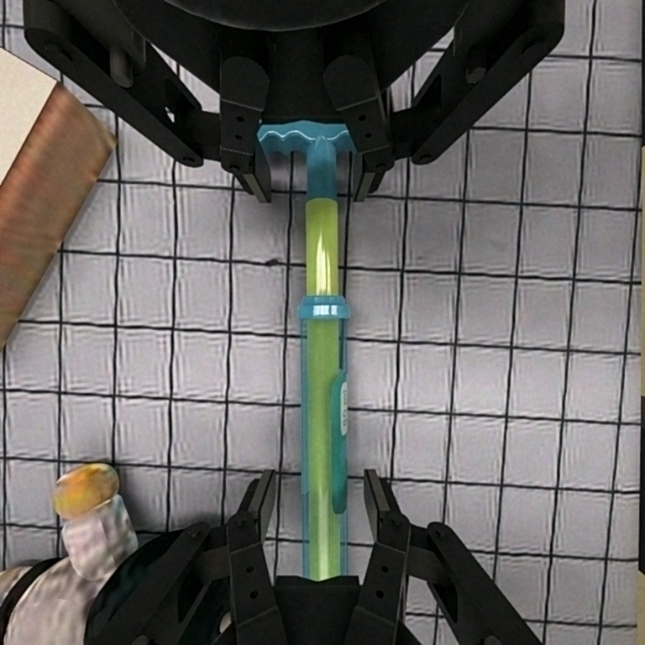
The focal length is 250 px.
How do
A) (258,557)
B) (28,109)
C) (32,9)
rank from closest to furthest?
(32,9), (258,557), (28,109)

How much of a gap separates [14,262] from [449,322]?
10.85 inches

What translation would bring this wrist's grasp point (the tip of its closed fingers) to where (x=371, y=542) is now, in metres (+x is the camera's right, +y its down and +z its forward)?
(0.036, 0.051, 0.017)

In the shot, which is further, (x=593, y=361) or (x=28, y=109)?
(x=593, y=361)

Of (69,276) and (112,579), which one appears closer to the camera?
(112,579)

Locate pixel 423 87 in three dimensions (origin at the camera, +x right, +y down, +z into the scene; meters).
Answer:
(0.041, -0.095, 0.103)

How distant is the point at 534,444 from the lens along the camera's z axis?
17.6 cm

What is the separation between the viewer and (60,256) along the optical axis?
0.564ft

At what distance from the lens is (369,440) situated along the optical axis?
17.6 cm

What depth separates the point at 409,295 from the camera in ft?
0.567

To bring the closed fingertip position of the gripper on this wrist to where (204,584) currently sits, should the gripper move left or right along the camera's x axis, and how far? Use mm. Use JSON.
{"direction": "left", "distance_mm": 49}

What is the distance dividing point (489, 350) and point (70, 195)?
0.956 feet

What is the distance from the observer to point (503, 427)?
17.6cm

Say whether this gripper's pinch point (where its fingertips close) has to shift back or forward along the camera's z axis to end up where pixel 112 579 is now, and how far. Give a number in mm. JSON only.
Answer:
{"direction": "back", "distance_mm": 27}

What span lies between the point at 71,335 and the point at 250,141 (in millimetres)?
182

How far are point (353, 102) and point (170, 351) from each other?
0.173 meters

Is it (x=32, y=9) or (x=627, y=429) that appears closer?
(x=32, y=9)

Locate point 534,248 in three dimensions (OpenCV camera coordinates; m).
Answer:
(0.143, -0.050, 0.172)

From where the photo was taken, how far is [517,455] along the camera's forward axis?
0.580 ft

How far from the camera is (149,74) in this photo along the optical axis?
8.6 cm

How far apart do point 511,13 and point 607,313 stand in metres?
0.196

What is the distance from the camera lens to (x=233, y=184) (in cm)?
17.0

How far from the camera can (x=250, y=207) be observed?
0.171 meters

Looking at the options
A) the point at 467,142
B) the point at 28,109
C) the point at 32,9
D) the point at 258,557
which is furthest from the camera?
the point at 467,142

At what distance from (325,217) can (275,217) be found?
4.2 centimetres

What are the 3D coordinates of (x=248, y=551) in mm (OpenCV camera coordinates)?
(-29, 89, 99)

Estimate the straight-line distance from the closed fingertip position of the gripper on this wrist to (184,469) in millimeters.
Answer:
95
